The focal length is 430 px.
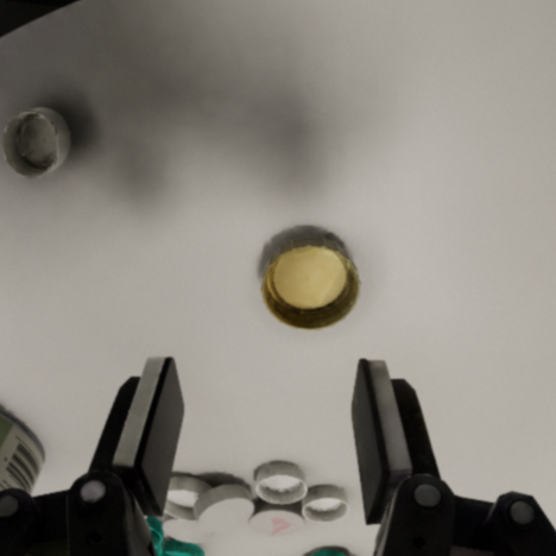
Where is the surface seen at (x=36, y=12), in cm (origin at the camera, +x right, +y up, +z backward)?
(-45.2, 52.1, -62.8)

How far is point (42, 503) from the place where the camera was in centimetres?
7.1

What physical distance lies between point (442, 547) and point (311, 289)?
5.32 inches

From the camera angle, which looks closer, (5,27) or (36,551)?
(36,551)

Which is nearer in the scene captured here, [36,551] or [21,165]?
[36,551]

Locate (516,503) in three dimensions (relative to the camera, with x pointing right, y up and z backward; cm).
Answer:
(4.5, -4.1, -6.4)

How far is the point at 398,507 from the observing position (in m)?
0.067

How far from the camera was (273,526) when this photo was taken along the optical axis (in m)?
0.263

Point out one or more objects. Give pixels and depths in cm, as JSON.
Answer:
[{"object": "white cap", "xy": [337, 501], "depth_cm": 26.5}, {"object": "small disc", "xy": [308, 264], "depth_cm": 18.1}, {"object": "round cap", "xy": [37, 140], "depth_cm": 15.5}]

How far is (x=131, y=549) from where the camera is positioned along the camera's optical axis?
5.9cm

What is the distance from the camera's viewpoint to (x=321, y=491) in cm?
25.4

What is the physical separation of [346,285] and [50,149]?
0.139 metres

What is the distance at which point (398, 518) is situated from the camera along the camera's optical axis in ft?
0.212

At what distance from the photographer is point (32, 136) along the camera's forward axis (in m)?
0.154

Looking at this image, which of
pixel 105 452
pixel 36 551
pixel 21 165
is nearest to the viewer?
pixel 36 551

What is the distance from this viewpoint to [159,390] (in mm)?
96

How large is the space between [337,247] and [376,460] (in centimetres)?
10.2

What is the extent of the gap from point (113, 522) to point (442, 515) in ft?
0.194
